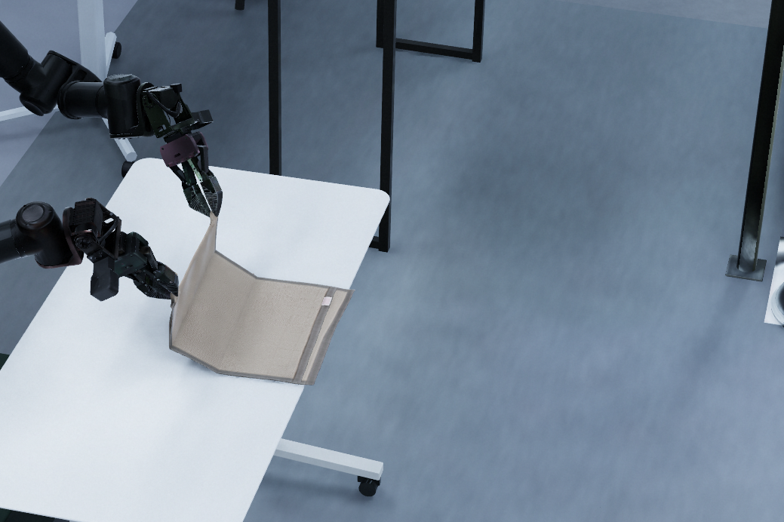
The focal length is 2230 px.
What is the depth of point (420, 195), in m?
6.359
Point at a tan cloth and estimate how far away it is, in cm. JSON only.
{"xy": [272, 327], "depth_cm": 449.2}
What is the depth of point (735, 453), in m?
5.415
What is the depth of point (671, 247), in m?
6.143
